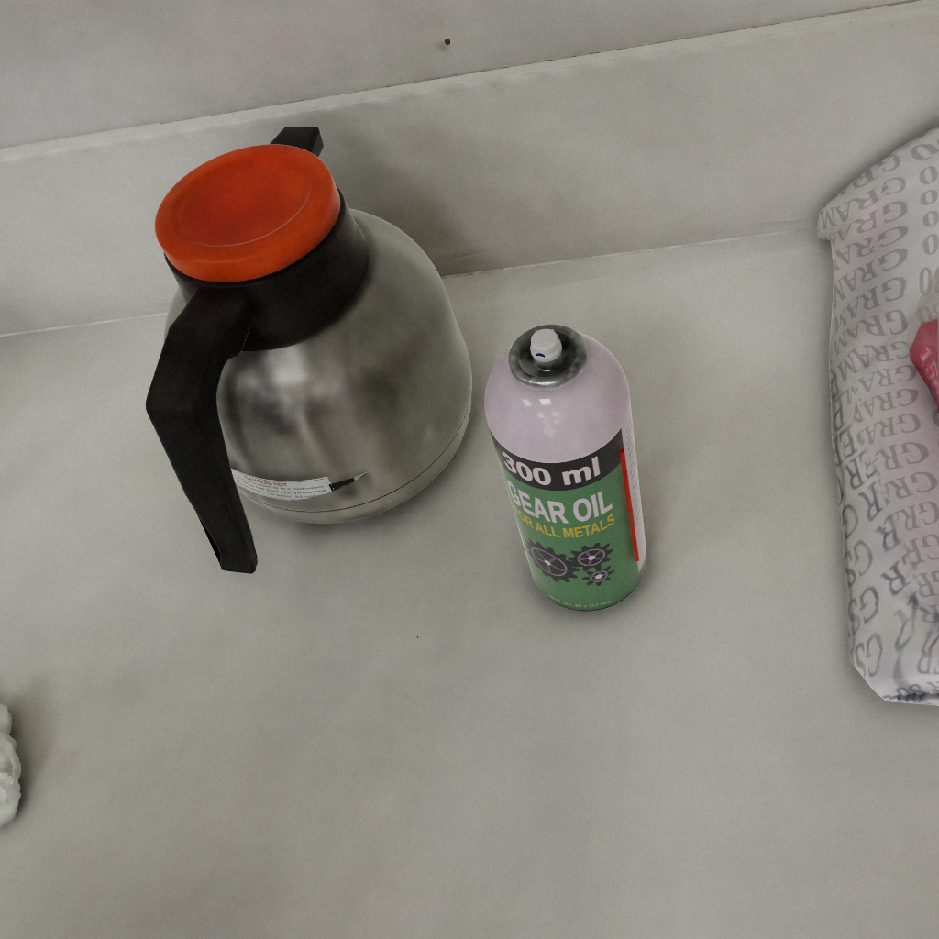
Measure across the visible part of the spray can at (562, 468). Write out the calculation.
True span ≈ 6.1 cm
Endpoints: (502, 475), (636, 460)
Span in the image = √((636 - 502)² + (475 - 460)²) = 135 px
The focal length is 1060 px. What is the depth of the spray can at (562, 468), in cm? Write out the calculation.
Distance from the camera = focal length · true span / span in the image = 1060 · 6.1 / 135 = 47.9 cm
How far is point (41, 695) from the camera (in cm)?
59.4
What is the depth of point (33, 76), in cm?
60.7
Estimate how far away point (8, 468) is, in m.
0.698
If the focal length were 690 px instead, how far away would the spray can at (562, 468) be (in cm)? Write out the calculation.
Distance from the camera = focal length · true span / span in the image = 690 · 6.1 / 135 = 31.2 cm
